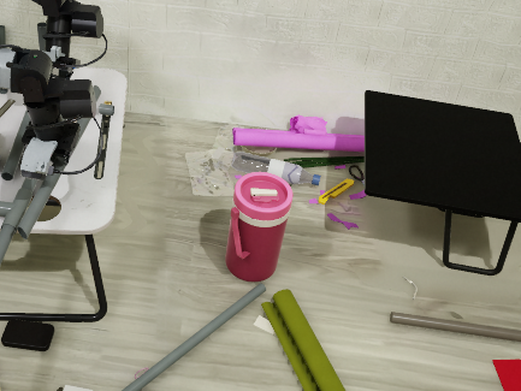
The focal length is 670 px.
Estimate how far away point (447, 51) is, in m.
1.905
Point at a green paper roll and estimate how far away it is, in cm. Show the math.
Pixel: (312, 355)
Endpoints: (286, 354), (317, 338)
Size in the image = sqrt((317 - 286)**2 + (354 - 338)**2) = 35 px
Physical size ~ 7.8 cm
Depth = focal length * physical size / size in the image = 670 * 7.8 / 35 = 149.3 cm
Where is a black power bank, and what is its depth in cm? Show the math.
Pixel: (27, 330)
Endpoints: (3, 331), (52, 338)
Size in the image = sqrt((52 - 3)**2 + (338 - 331)**2) = 49 px
Physical size ~ 10.6 cm
Depth = focal length * physical size / size in the image = 670 * 10.6 / 49 = 144.9 cm
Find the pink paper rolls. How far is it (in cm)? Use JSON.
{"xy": [299, 131], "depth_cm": 199.6}
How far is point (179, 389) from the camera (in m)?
1.403
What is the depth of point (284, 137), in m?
1.966
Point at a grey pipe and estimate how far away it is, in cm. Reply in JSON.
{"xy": [462, 329], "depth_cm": 155.4}
